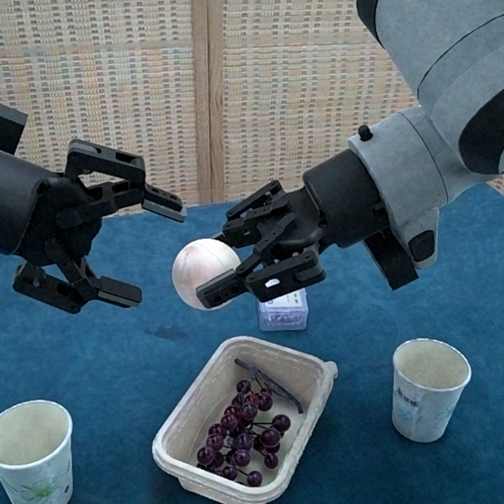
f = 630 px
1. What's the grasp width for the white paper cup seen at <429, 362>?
Roughly 6.4 cm.
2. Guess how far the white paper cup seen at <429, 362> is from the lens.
Roughly 64.7 cm.
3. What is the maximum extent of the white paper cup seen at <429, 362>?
Roughly 10.1 cm.
